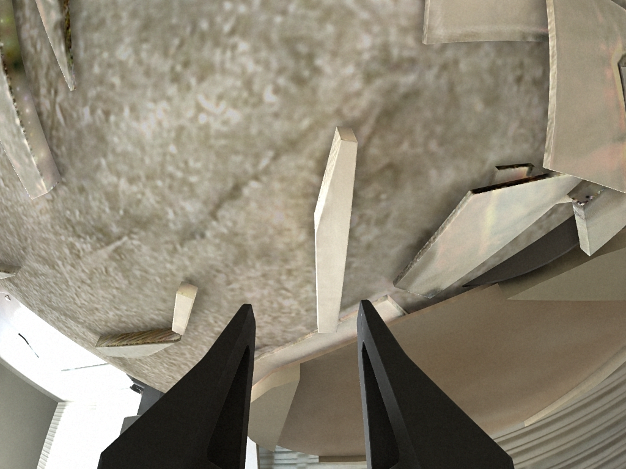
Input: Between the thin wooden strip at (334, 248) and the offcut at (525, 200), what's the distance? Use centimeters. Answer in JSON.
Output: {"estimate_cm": 9.7}
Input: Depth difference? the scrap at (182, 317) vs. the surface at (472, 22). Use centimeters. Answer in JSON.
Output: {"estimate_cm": 9.5}
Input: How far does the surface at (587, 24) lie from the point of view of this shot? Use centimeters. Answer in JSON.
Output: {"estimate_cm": 6.6}
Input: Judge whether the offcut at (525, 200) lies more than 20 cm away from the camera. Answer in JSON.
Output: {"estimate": false}
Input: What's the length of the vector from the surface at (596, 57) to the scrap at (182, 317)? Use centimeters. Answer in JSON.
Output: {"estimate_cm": 25.6}
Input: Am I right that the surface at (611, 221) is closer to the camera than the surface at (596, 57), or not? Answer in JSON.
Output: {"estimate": false}
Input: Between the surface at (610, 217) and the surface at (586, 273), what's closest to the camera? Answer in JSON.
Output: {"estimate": "surface at (610, 217)"}
